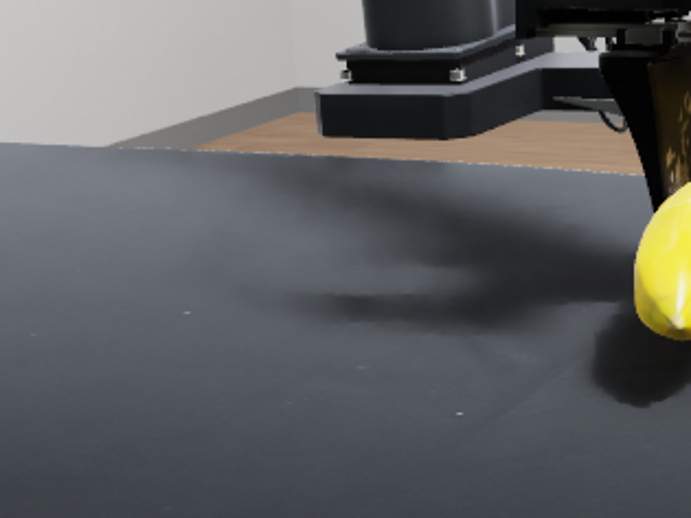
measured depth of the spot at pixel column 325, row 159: 94 cm.
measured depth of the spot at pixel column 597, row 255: 70 cm.
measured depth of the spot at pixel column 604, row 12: 62 cm.
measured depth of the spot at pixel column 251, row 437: 53 cm.
